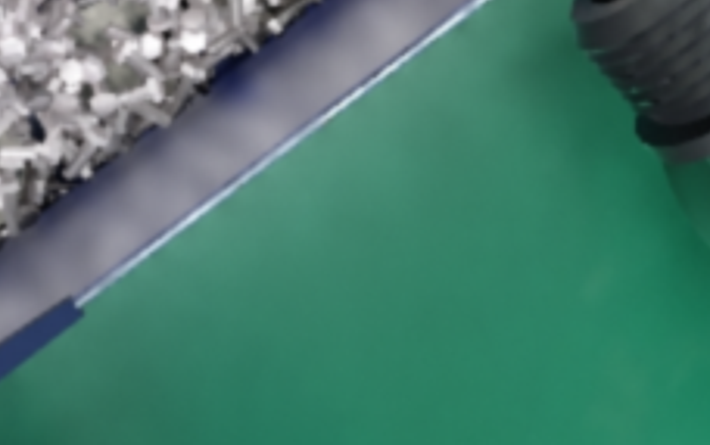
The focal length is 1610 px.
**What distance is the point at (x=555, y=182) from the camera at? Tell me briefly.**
Looks like 10.6 inches.

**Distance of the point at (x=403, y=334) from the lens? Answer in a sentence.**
I'd estimate 10.8 inches.

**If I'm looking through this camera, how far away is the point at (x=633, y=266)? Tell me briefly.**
Roughly 10.9 inches from the viewpoint.

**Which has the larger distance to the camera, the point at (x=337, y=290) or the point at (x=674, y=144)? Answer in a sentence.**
The point at (x=337, y=290) is further away.

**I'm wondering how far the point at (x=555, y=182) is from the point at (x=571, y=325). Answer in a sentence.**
It's about 1.0 inches.

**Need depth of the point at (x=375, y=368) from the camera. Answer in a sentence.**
The depth is 10.8 inches.

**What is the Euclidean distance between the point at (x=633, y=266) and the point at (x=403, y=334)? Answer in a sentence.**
My estimate is 1.6 inches.

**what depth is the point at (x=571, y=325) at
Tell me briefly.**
Approximately 10.9 inches.

